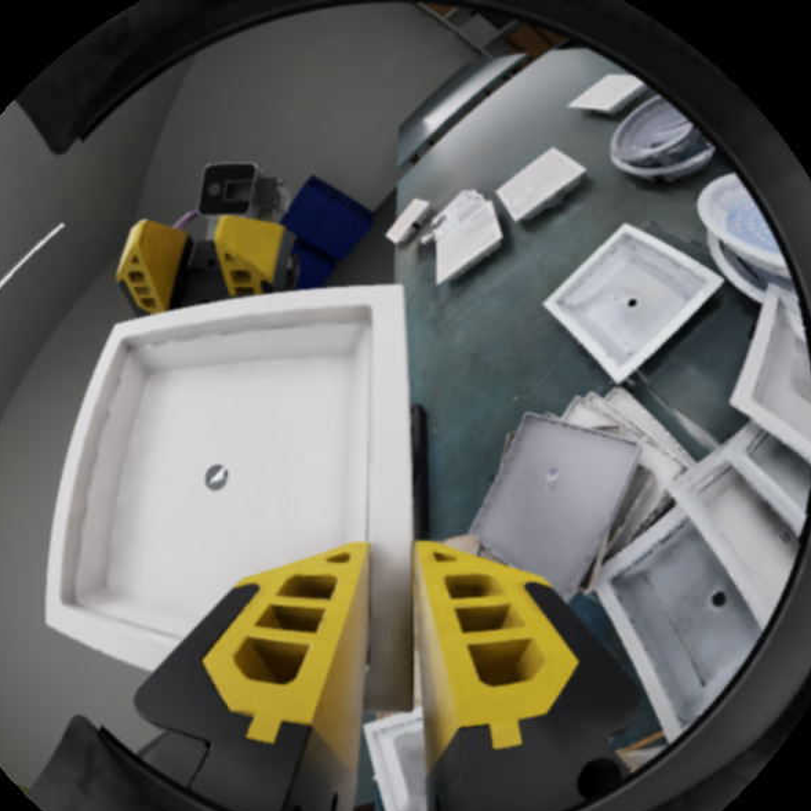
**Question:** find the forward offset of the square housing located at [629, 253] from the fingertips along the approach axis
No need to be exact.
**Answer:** About 28 centimetres.

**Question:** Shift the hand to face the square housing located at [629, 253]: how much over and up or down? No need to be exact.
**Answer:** Right 26 centimetres; up 13 centimetres.

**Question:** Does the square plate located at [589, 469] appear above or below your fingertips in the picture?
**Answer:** Above.

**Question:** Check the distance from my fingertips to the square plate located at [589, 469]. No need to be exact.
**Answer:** About 20 centimetres.

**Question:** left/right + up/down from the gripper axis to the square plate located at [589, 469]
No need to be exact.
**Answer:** Right 14 centimetres; down 5 centimetres.

